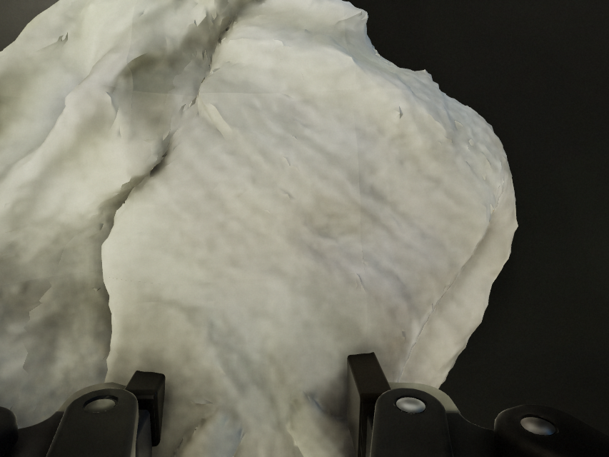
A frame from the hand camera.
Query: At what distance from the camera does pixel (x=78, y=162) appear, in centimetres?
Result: Maybe 9.8 cm.
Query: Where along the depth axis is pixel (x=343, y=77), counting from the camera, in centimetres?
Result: Estimated at 11.1 cm.
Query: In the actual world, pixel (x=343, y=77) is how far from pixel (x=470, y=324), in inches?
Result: Roughly 2.9 in.
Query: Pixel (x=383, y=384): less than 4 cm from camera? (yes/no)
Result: No.
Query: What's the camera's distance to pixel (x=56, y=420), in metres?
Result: Estimated at 0.081 m.
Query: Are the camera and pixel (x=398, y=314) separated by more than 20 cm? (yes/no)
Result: No.
